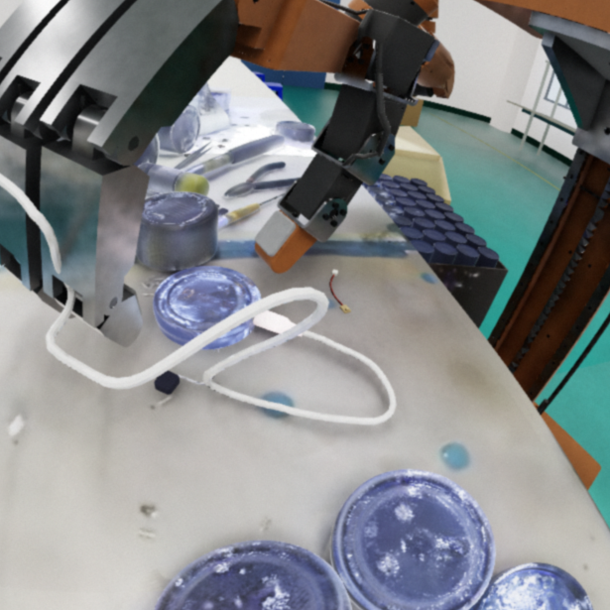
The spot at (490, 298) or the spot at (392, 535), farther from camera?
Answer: As for the spot at (490, 298) and the spot at (392, 535), the farther away is the spot at (490, 298).
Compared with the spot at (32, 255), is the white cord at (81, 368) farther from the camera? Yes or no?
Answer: no
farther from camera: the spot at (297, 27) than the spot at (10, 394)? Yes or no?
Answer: no
